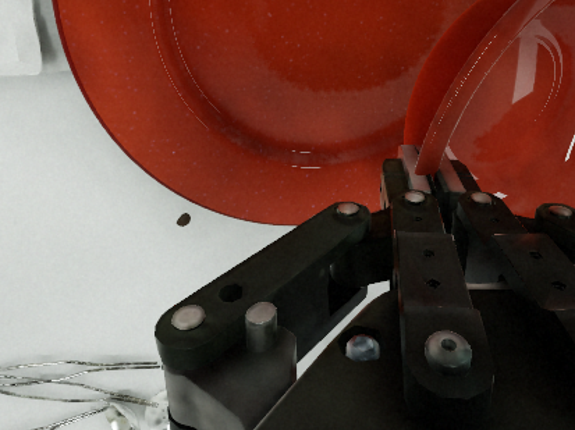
The point at column 414, row 192 sits 0.122 metres from the camera.
Straight-line distance, the point at column 341, row 21 to the small steel ladle @ column 116, row 418: 0.322 metres.
Along the camera's viewing axis, the small steel ladle @ column 116, row 418 is 0.386 metres out.
The segment joining the point at column 332, row 123 and the point at column 87, row 160 has a length of 0.132 metres.
Taking depth into account, the point at column 401, row 393 and the point at column 487, row 25 are 0.109 metres apart.
The point at column 332, row 123 has a depth from the camera of 0.263 metres.
Comparing how far the point at column 87, row 160 and the point at column 401, row 393 are from the camera, the farther is the point at column 87, row 160.
